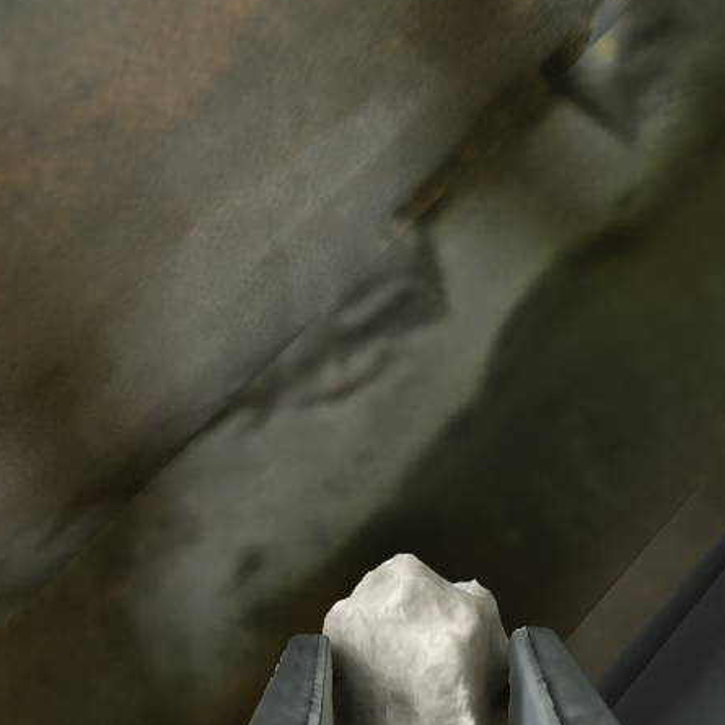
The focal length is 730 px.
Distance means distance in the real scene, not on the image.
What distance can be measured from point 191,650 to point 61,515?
0.255ft

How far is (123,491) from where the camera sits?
0.958 feet

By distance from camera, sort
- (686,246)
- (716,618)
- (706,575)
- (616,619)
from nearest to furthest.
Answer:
(716,618)
(706,575)
(616,619)
(686,246)

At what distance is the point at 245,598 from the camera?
11.71 inches

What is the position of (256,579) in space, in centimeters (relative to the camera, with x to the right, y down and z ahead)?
(-4.3, 8.8, 29.9)

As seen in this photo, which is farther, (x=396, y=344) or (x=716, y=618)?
(x=396, y=344)

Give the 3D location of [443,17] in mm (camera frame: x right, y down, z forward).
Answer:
(25, -107, 225)

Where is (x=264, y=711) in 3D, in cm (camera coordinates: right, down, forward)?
(-1.0, 3.6, 7.7)

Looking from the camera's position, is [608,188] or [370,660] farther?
[608,188]

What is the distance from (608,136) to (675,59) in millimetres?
53

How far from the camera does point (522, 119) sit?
0.338m

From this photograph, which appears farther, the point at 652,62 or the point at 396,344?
the point at 652,62

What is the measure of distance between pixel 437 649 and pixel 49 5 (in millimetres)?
108

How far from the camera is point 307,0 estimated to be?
0.163m

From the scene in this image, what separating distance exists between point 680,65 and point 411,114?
0.169m

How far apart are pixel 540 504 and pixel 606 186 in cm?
14.7

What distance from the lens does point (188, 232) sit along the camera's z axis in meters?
0.201

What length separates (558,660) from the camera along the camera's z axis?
3.32 inches

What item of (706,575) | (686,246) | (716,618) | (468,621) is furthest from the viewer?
(686,246)

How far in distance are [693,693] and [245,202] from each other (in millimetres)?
165

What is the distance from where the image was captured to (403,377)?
12.38 inches

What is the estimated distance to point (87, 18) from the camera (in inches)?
4.68

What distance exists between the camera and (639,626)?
28.2cm
